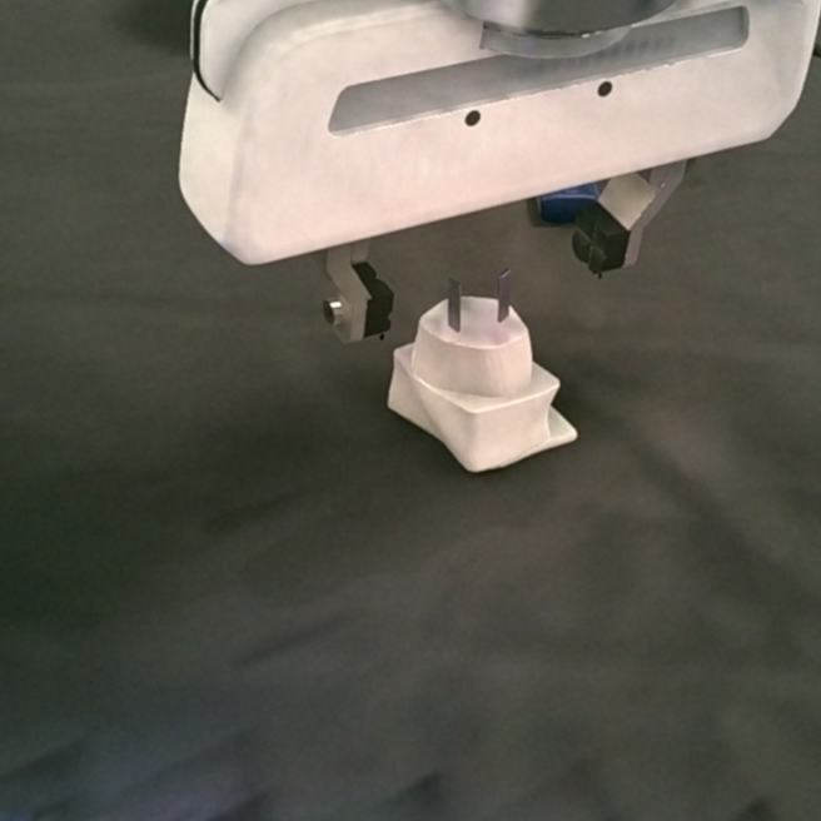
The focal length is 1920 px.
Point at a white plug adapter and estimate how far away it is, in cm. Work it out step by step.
Location: (493, 382)
Opposite edges: (440, 303), (500, 466)
Span in pixels = sqrt((500 - 440)**2 + (466 - 303)**2) = 174 px
Actual span ~ 5.7 cm
Depth = focal length * actual span / span in pixels = 1920 * 5.7 / 174 = 62.9 cm
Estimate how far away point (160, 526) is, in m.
0.590
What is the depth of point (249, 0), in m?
0.497
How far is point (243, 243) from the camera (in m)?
0.527
